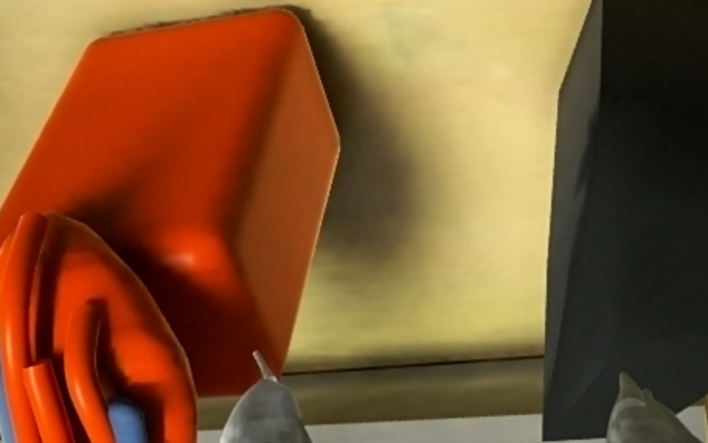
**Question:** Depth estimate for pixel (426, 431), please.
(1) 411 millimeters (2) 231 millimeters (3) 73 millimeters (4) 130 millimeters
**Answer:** 1

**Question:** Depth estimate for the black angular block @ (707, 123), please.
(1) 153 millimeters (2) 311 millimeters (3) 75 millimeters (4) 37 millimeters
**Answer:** 2

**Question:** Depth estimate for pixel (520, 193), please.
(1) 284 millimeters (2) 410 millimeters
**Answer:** 2

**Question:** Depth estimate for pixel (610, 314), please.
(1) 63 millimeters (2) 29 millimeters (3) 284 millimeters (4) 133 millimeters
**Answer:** 3

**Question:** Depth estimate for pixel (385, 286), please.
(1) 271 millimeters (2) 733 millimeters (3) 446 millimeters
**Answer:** 3

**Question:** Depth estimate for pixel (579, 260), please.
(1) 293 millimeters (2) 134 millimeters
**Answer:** 1

